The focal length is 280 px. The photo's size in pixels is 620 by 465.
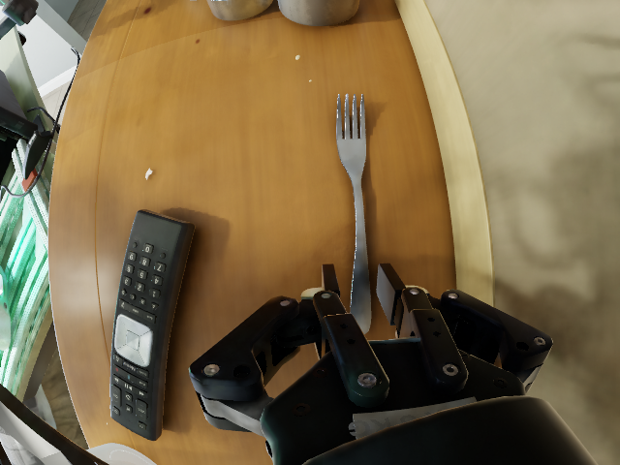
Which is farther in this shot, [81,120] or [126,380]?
[81,120]

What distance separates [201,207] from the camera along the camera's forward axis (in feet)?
0.66

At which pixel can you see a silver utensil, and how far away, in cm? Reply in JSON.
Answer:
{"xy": [351, 163], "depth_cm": 19.7}

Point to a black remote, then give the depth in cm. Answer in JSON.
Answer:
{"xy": [148, 314], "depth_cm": 16.8}

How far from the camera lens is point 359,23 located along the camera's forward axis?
0.699ft

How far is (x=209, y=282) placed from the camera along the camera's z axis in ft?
0.64

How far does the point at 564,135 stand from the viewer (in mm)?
81

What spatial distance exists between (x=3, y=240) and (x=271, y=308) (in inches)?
23.73

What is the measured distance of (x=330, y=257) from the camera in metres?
0.20

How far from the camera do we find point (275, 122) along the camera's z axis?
205 mm

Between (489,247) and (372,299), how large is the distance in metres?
0.09

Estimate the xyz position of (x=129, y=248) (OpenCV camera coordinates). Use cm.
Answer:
(-13.1, 1.2, 17.5)

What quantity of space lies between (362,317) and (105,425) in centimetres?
28.7

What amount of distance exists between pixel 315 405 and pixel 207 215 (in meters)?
0.17

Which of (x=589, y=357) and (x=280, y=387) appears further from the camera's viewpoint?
(x=280, y=387)

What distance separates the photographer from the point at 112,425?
186 mm

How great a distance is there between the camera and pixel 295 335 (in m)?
0.12

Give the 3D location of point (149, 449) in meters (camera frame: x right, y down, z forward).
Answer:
(-0.157, 0.213, 0.183)
